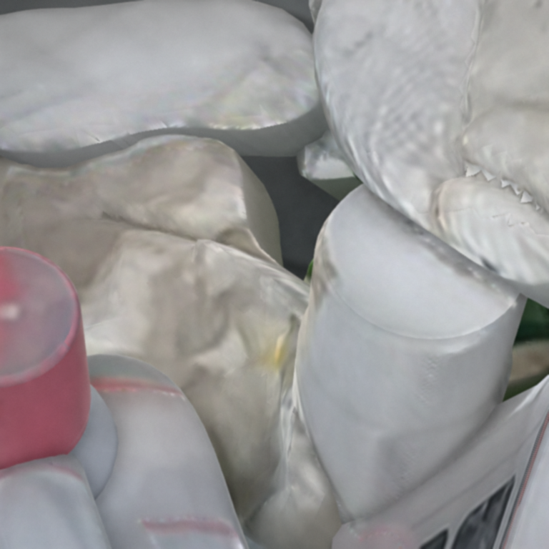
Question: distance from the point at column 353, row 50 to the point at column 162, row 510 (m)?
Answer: 0.137 m

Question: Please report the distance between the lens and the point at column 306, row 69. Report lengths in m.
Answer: 0.662 m

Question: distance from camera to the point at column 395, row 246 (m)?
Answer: 0.480 m

